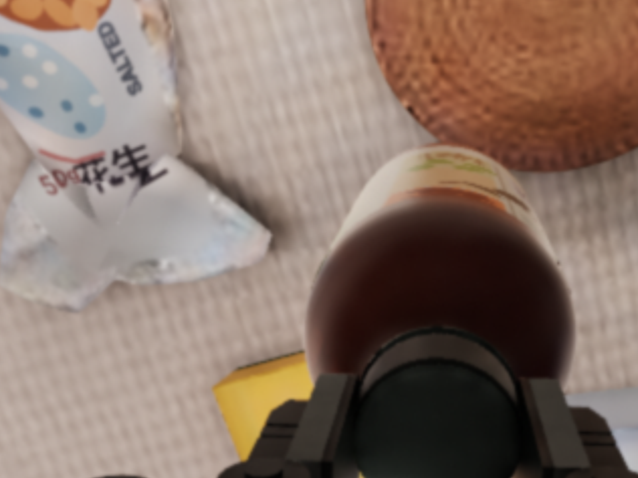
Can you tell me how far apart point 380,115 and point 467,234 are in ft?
0.75

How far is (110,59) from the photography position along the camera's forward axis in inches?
15.20

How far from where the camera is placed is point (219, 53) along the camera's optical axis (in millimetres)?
403

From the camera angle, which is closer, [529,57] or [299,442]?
[299,442]

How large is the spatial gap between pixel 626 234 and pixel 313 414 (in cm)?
30.1

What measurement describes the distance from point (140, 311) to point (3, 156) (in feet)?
0.30

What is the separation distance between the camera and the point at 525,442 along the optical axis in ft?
0.45

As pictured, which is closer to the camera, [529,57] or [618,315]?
[529,57]

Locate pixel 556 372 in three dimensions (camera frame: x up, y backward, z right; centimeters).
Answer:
(-2.7, -17.8, 4.9)

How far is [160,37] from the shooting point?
0.39m

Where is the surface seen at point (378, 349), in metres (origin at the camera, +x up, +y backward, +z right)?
(-0.021, -0.165, 0.011)

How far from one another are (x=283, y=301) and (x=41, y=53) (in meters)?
0.15

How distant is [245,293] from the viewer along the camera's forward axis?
0.43 m

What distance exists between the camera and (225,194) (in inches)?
15.64

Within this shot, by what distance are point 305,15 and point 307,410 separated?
0.28 m

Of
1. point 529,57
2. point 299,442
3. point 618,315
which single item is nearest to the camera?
point 299,442

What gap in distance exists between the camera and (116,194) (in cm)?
40.1

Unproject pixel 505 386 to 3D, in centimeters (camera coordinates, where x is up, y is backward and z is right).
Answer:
(-2.4, -14.4, 3.1)

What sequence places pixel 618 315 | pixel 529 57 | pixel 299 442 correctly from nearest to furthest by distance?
pixel 299 442 → pixel 529 57 → pixel 618 315

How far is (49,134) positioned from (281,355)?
142 mm

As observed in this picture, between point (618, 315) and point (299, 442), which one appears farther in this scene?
point (618, 315)

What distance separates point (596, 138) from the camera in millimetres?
386

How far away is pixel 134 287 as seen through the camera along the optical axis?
1.413ft
